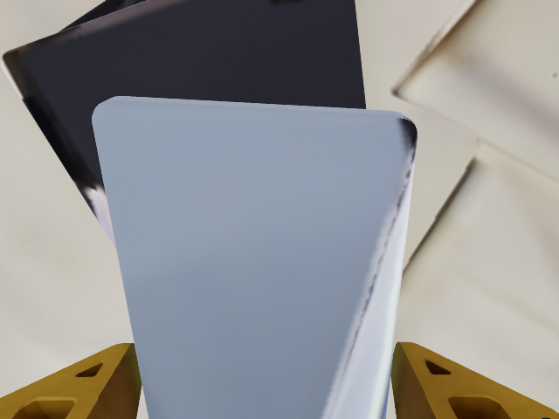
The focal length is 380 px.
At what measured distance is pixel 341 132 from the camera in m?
0.07

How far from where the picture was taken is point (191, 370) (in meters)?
0.10

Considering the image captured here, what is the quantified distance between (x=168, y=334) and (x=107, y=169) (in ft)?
0.14

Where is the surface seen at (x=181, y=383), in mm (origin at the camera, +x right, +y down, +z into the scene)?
(-26, 45, 100)

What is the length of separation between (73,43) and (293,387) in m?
0.11

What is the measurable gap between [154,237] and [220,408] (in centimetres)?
5.4

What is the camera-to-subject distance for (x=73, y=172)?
11.7 centimetres

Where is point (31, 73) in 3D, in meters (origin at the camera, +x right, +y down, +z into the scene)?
(-0.067, -0.037, 0.104)

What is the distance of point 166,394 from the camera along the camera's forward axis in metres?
0.10

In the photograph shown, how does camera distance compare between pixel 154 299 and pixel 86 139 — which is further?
pixel 86 139

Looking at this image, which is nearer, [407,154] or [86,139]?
[407,154]

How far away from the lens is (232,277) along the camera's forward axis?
86 millimetres

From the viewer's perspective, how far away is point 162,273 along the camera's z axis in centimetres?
8.5

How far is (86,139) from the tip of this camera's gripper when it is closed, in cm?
8.0

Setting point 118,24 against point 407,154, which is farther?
point 118,24

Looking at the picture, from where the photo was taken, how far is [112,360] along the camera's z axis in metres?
0.09

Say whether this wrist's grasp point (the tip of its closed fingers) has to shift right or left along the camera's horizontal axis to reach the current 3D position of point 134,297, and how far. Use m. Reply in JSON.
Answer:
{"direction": "left", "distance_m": 0.030}

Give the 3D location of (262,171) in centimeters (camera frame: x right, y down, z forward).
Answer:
(-0.3, -0.7, 7.5)

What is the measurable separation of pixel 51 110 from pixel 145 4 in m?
0.04

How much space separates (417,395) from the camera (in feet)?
0.29

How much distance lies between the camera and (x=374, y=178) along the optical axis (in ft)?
0.25

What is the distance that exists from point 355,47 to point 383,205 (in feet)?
0.16

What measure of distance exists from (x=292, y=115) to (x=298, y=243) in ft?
0.09

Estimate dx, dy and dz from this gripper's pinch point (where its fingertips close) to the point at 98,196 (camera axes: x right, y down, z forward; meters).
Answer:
(-0.053, -0.042, 0.016)
